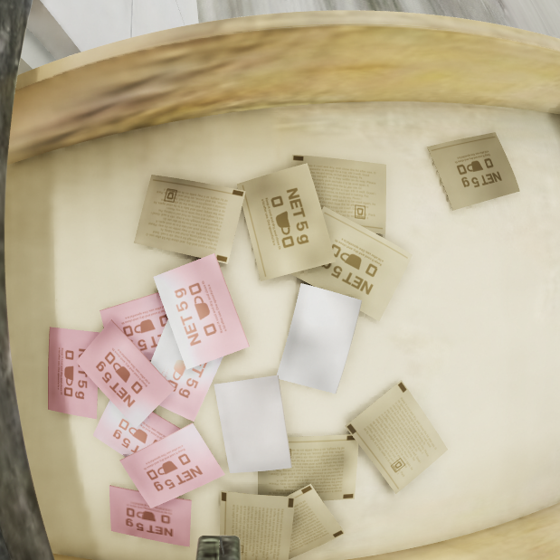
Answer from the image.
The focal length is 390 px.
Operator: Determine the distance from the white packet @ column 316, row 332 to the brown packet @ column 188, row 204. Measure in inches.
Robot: 4
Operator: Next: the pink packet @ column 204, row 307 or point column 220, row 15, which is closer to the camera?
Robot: pink packet @ column 204, row 307
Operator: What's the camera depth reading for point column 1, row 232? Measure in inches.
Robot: 4
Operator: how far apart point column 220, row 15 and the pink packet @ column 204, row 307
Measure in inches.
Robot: 46
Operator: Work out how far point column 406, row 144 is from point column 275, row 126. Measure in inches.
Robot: 3
